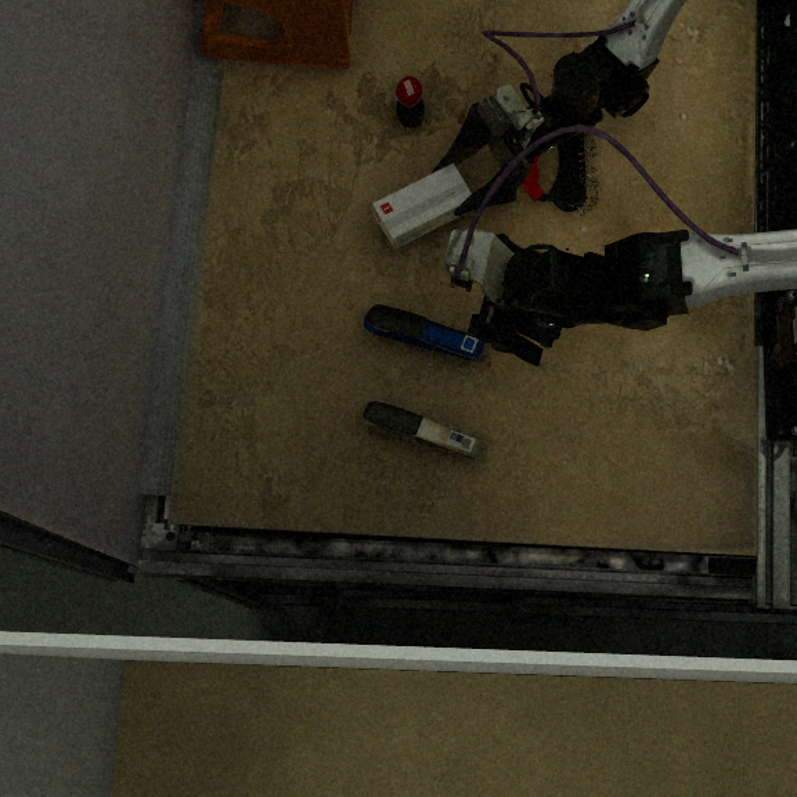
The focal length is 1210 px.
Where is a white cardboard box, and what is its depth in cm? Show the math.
Pixel: (399, 212)
Opposite edges: (380, 227), (466, 185)
Apparent size = √((466 - 380)² + (227 - 185)²) = 96 px
Actual size ≈ 11.7 cm
Distance = focal length × actual size / apparent size = 1210 × 11.7 / 96 = 147.5 cm
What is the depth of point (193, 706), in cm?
137.9
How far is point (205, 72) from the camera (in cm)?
154.9
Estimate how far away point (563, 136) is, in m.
1.455
